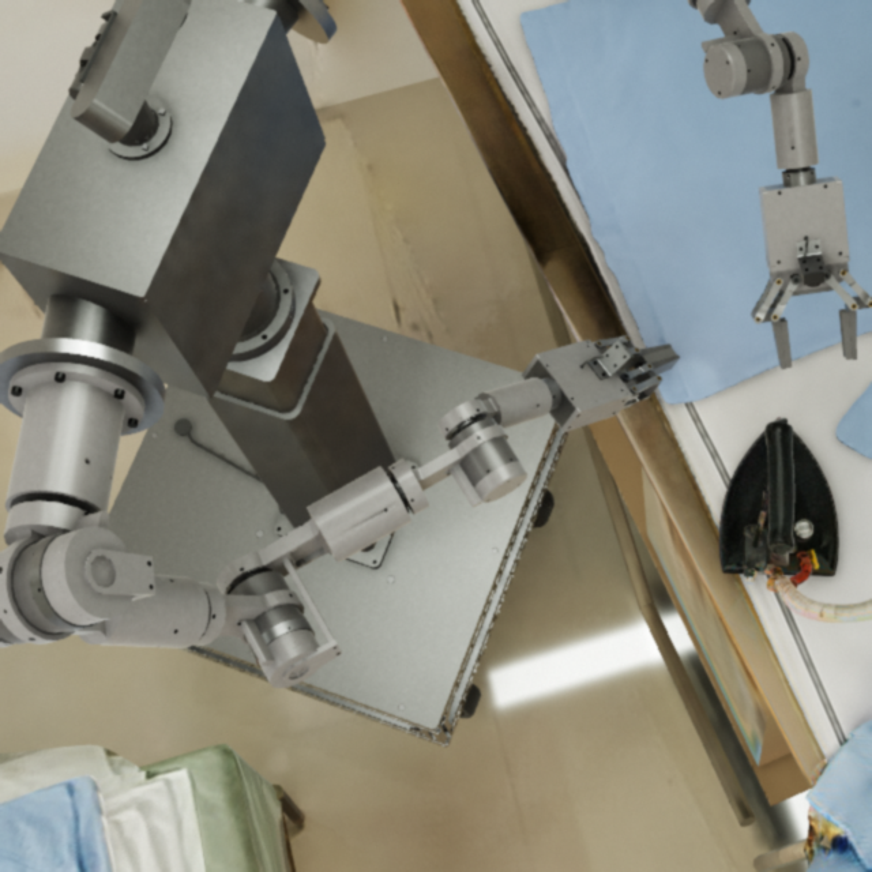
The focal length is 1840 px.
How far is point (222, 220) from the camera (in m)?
1.815
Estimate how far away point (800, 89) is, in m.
2.053
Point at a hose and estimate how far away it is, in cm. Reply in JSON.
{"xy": [839, 611], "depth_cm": 209.5}
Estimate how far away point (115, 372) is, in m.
1.728
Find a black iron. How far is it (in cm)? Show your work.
Position in the image: (766, 536)
Endpoints: (722, 504), (835, 504)
Apparent size = 835 - 722 = 113 px
True size ≈ 13.6 cm
Distance from the camera = focal length * true size / apparent size = 1840 * 13.6 / 113 = 221.5 cm
